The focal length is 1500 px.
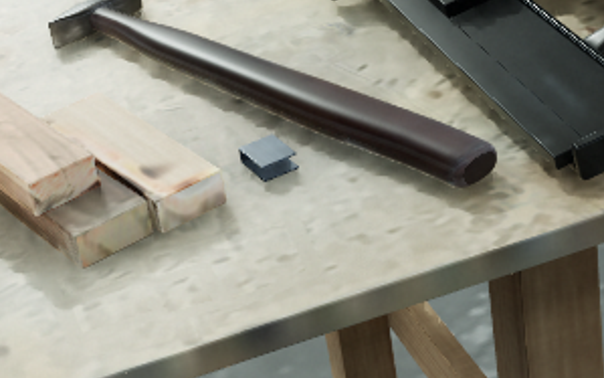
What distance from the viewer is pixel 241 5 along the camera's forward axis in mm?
1155

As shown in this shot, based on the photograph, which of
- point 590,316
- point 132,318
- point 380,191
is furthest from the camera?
point 590,316

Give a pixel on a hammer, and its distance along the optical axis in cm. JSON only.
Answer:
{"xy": [205, 63], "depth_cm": 103.1}

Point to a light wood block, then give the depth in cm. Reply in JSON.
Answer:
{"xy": [39, 168], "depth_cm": 88.4}

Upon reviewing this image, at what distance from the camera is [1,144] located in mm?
918

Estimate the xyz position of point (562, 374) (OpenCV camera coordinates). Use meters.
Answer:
(0.201, 0.144, 1.177)

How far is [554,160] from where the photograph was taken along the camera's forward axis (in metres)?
0.864

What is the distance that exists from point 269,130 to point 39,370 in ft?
0.853

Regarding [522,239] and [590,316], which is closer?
[522,239]

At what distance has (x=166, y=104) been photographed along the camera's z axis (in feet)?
3.389

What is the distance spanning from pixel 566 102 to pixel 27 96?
1.296ft

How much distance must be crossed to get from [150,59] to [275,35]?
93 millimetres

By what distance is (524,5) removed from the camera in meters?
1.007

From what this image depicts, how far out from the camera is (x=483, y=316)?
2.049 m

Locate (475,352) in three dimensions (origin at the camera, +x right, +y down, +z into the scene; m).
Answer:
(0.227, 0.214, 1.984)

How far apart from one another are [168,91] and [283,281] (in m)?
0.264

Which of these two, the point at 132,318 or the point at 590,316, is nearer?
the point at 132,318

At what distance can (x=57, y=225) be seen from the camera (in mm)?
871

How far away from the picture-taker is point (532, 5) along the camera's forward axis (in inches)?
39.26
